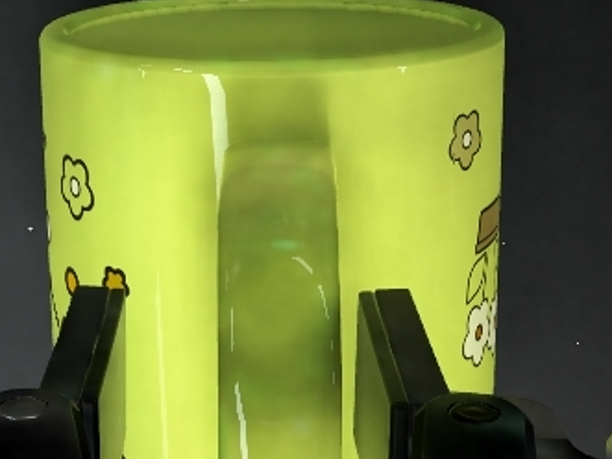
Point (344, 345) — depth? (Unit: cm) Roughly is fine. Reply in plain English.

22 cm or so.

Point (226, 367) — depth? (Unit: cm) Roughly is fine. Reply in plain English.

19 cm or so.

Point (520, 300) — depth? (Unit: cm) Roughly is fine. Reply in plain English.

31 cm or so.

